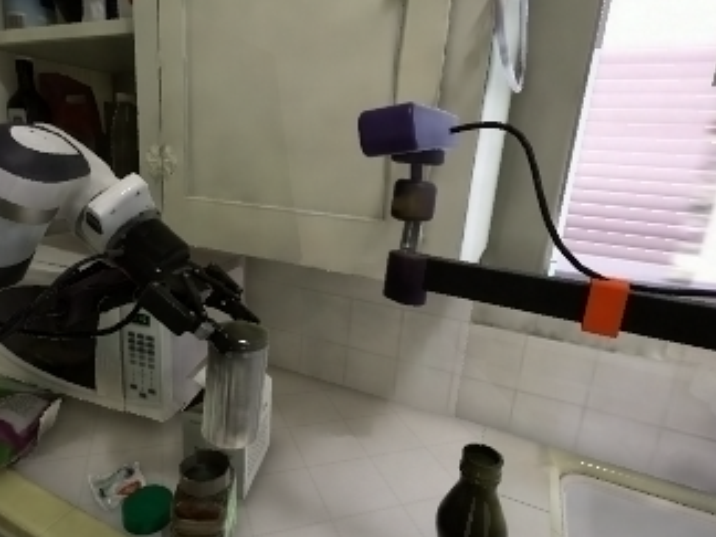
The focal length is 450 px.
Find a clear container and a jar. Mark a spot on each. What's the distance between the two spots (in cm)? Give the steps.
Clear container: pixel (230, 423), depth ≈ 50.6 cm
Jar: pixel (213, 482), depth ≈ 51.1 cm
Difference in the image plane ≈ 7.3 cm
Depth difference = 51.1 - 50.6 = 0.5 cm
Distance = √(difference in the image plane² + depth difference²) = √(7.3² + 0.5²) = 7.3 cm
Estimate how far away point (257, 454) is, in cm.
69.1
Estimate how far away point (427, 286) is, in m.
0.350
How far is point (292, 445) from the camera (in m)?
0.768
